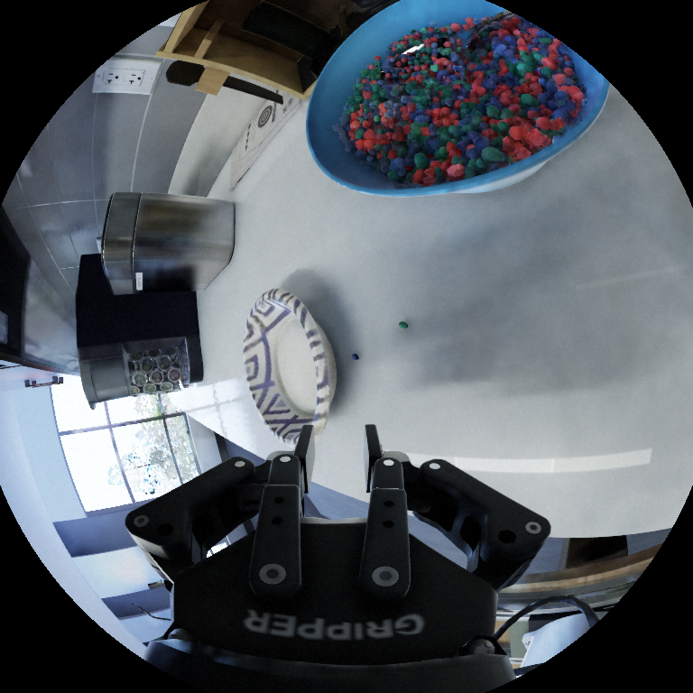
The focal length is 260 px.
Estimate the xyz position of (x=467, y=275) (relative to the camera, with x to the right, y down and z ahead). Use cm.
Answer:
(7.1, -4.1, 13.5)

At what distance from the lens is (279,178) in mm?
262

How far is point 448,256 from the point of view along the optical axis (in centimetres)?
14.2

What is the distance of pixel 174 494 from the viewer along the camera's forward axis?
6.5cm

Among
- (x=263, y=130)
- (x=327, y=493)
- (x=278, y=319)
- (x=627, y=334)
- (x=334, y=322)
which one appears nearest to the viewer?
(x=627, y=334)

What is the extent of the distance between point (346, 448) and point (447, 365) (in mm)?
129

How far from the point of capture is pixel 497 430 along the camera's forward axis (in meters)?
0.130

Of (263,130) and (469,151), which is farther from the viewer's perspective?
(263,130)

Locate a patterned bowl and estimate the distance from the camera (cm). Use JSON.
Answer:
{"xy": [294, 399], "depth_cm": 27.6}

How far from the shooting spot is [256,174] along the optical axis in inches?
11.98

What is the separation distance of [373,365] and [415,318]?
0.051m

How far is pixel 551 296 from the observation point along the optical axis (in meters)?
0.102

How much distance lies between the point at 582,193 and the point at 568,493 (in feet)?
0.554

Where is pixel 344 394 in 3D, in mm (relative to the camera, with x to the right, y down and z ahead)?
(-2, 42, 220)

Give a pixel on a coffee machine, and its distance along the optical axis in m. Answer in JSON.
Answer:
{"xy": [148, 323], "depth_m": 0.474}

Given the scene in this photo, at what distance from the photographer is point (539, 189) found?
0.094 m

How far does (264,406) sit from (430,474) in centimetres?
22.4

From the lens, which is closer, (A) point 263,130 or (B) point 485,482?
(B) point 485,482

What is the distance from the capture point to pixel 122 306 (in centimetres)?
42.8

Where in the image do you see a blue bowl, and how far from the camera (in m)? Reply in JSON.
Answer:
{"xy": [334, 91], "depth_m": 0.118}

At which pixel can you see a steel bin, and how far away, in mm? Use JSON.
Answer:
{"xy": [191, 229], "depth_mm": 309}
